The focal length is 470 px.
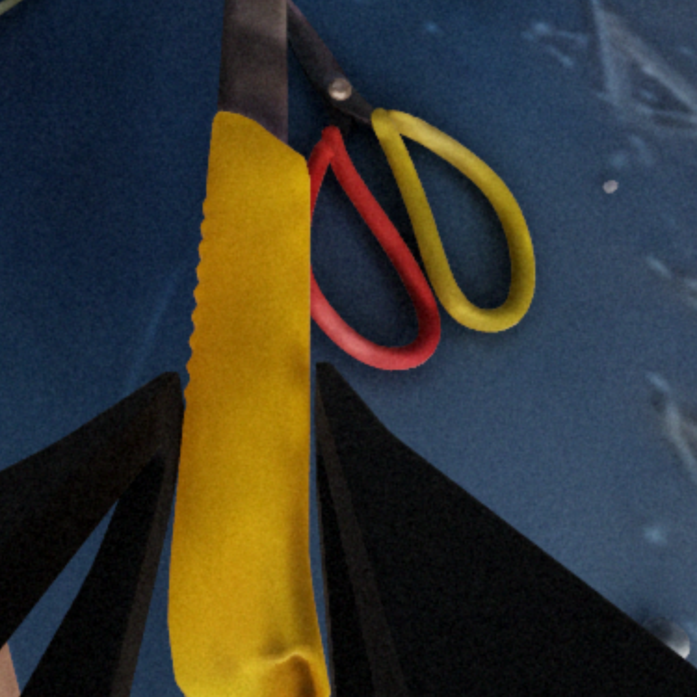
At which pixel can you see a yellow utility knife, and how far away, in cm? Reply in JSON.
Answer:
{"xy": [214, 582], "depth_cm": 8.7}

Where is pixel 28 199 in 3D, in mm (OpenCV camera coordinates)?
(-106, -49, 137)

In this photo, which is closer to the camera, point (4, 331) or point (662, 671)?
point (662, 671)

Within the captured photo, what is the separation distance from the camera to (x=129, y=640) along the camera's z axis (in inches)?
2.92

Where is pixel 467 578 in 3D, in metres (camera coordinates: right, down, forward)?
(0.008, 0.016, 0.038)

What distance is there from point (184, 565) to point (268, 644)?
0.019m

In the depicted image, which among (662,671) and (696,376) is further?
(696,376)

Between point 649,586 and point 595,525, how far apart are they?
0.93 inches

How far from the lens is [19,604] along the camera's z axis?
4.5 cm

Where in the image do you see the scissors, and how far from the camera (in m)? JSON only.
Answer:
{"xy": [324, 80], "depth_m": 0.166}

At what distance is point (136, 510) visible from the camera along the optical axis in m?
0.081

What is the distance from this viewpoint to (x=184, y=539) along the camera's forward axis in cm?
8.8

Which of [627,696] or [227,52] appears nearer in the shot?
[627,696]

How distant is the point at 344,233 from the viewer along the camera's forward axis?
0.545 feet

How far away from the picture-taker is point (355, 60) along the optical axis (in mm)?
181

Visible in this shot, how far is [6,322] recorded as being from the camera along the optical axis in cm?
13.1

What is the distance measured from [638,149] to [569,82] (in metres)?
0.043

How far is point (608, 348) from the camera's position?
187 mm

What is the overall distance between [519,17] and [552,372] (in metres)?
0.168
